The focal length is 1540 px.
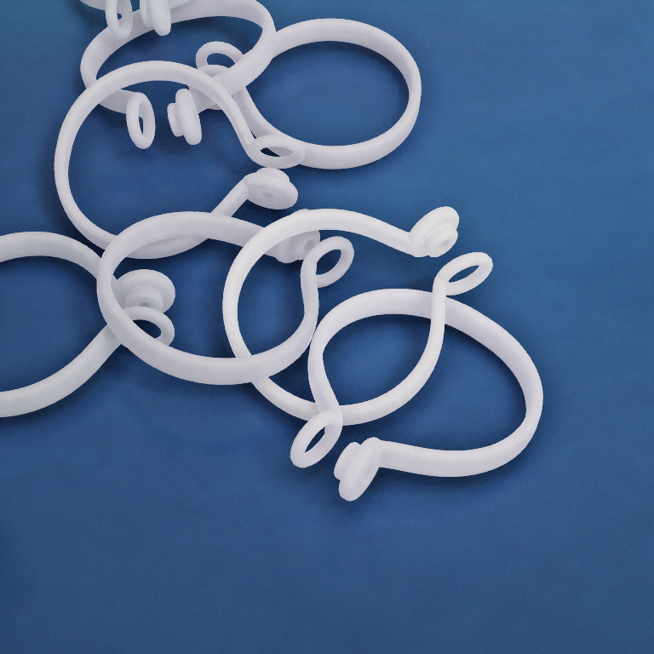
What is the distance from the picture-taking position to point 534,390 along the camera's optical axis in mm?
304

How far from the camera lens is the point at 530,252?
0.339 m

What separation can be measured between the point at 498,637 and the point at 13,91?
185mm

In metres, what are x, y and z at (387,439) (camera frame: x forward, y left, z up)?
(0.306, -0.012, -0.022)

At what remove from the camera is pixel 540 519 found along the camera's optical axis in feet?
0.959

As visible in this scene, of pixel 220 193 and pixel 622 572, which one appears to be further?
pixel 220 193

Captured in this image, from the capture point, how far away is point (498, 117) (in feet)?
1.210

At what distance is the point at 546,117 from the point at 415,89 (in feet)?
0.105

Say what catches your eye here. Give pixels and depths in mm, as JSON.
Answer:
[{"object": "white plastic ring", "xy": [221, 371], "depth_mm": 299}]

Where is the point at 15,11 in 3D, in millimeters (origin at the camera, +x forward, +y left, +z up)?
(398, 80, 81)

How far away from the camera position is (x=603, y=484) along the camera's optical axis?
29.7 centimetres

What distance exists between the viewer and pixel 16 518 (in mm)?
296

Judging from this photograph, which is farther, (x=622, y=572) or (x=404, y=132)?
(x=404, y=132)

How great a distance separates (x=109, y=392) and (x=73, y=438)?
0.51 inches

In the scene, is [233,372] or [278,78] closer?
[233,372]

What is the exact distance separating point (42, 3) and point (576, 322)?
0.169 m

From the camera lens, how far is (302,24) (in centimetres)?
37.9

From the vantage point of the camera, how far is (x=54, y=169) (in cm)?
35.8
